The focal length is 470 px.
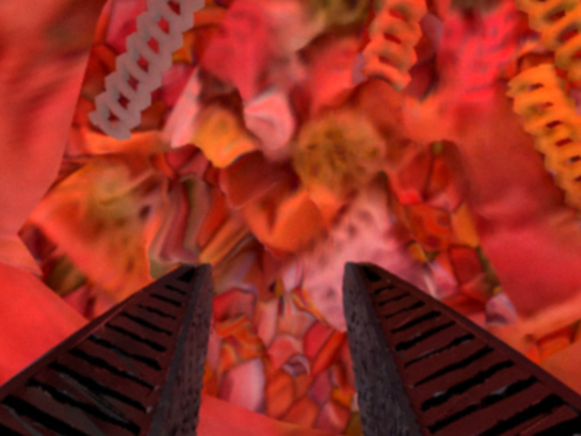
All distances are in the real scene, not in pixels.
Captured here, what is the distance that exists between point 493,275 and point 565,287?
0.073 feet

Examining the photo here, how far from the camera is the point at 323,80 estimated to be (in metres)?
0.131

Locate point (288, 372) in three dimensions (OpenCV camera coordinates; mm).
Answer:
(-1, 53, 160)

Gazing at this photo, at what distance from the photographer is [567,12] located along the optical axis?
130 mm

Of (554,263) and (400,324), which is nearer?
(400,324)

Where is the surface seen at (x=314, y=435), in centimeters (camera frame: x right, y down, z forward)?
(0.7, 6.7, 14.6)

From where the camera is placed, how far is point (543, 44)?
0.430 feet

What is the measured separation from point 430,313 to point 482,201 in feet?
0.249

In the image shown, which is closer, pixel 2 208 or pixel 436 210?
pixel 2 208

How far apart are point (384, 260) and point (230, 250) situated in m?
0.048

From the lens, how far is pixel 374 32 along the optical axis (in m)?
0.127

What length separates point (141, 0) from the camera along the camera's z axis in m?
0.127

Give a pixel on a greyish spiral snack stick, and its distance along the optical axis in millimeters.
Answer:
(100, 112), 127 millimeters

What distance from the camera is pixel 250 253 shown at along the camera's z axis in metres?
0.162

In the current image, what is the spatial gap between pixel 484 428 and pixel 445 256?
0.091m

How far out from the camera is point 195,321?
0.075 m

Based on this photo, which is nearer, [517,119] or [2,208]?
[2,208]

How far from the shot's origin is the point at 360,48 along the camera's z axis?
130mm
